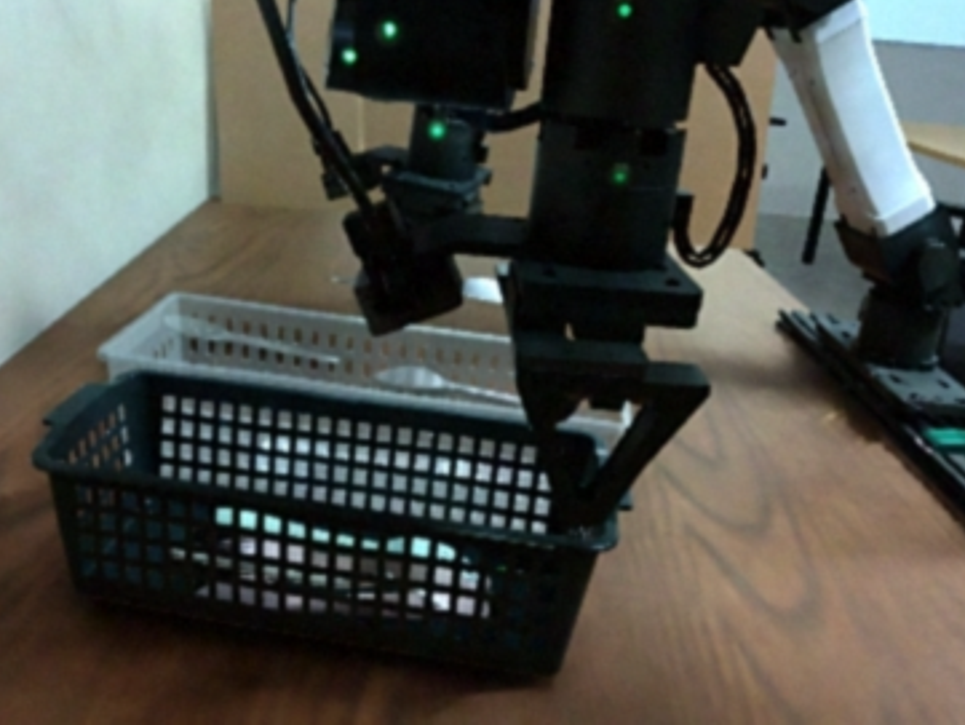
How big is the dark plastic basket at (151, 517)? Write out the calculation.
True size ≈ 27.3 cm
Opposite edges: (32, 463), (595, 559)
Size in the image = sqrt((595 - 32)^2 + (559 - 463)^2) = 571 px
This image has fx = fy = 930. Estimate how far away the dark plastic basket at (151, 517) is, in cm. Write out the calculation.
Distance from the camera = focal length * true size / size in the image = 930 * 27.3 / 571 = 44.5 cm
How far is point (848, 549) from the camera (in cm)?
60.3
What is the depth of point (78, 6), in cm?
86.8
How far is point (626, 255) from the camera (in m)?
0.351
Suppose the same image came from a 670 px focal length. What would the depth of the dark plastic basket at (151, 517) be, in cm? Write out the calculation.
Distance from the camera = focal length * true size / size in the image = 670 * 27.3 / 571 = 32.0 cm
